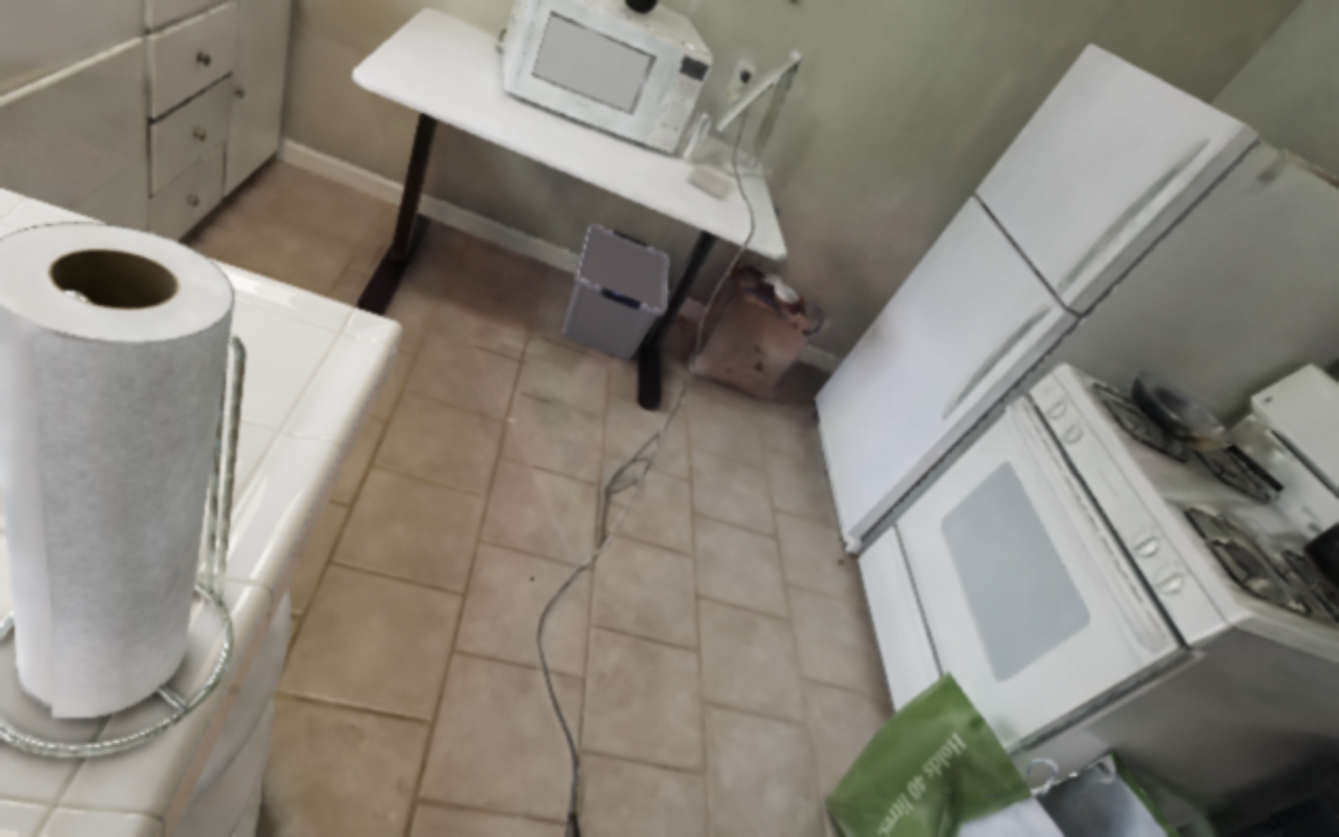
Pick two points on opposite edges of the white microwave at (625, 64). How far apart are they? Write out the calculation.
Real size ≈ 59.3 cm
Endpoints: (508, 22), (700, 92)
Size in the image = sqrt((700 - 508)^2 + (92 - 22)^2) = 204 px
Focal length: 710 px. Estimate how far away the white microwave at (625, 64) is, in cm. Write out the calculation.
Distance from the camera = focal length * real size / size in the image = 710 * 59.3 / 204 = 206.4 cm
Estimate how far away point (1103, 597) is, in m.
1.464
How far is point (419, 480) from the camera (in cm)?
181.6
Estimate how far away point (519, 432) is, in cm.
209.4
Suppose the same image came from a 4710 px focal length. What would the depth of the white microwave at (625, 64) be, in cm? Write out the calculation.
Distance from the camera = focal length * real size / size in the image = 4710 * 59.3 / 204 = 1369.1 cm
